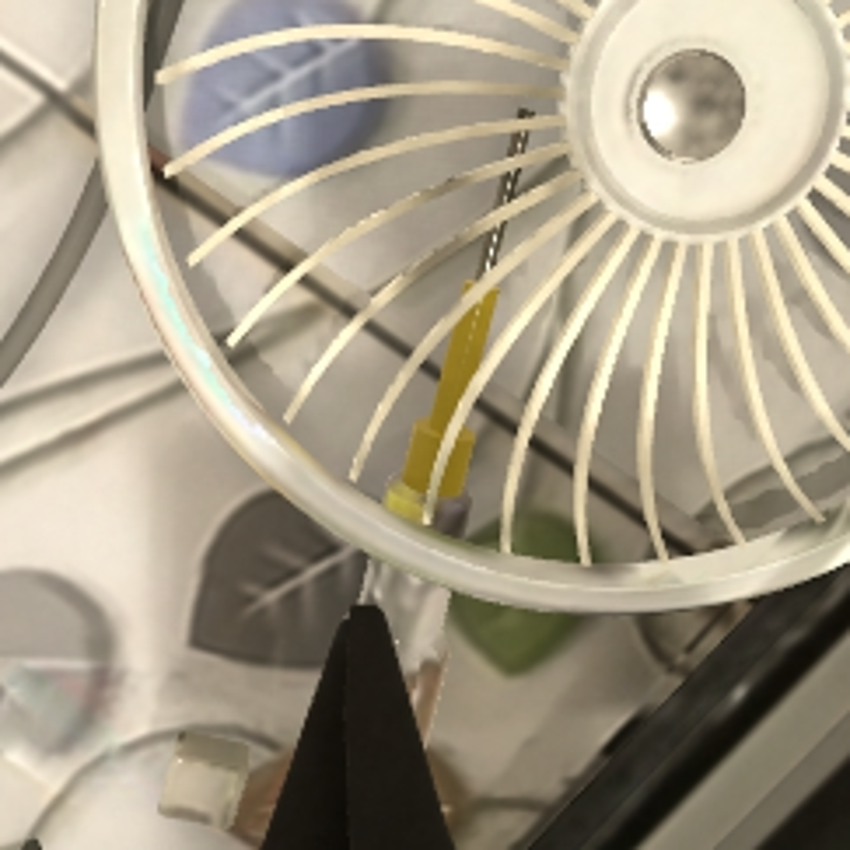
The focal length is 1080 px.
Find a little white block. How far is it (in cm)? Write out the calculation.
Location: (204, 785)
Opposite edges: (196, 821), (213, 738)
Size in the image = sqrt((213 - 196)**2 + (821 - 738)**2) = 85 px
True size ~ 1.8 cm
Depth = focal length * true size / size in the image = 1080 * 1.8 / 85 = 22.9 cm
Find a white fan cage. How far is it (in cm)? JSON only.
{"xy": [718, 85], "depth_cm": 17.2}
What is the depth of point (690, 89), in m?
0.171
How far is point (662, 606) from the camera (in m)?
0.208
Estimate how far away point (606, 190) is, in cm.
17.6
